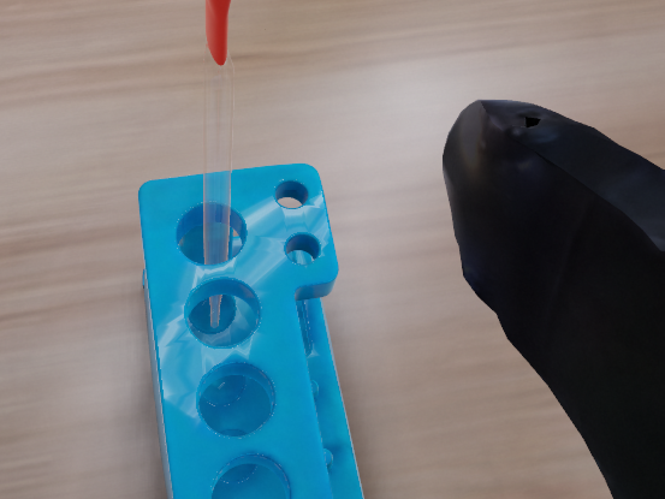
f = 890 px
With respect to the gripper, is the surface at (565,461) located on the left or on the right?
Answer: Right
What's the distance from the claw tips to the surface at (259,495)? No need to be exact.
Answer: 17 centimeters
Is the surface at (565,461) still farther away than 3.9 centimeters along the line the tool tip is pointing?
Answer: Yes
